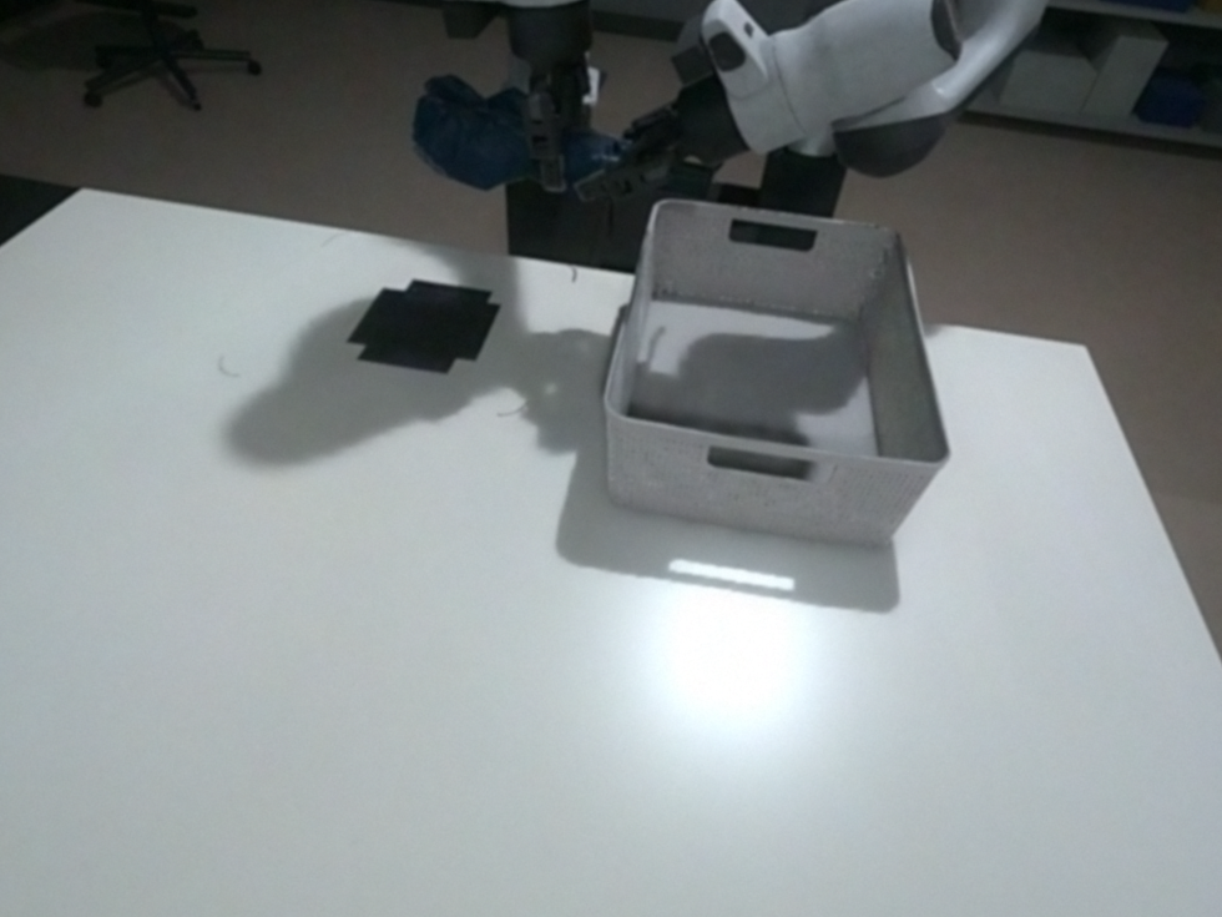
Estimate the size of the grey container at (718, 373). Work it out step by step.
Actual size: about 29.0 cm
Edge pixels: (614, 352), (938, 396)
Size in pixels = sqrt((938 - 614)^2 + (396 - 352)^2) = 327 px
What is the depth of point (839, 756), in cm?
53.9
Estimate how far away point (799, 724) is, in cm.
55.4
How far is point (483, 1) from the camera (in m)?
0.636
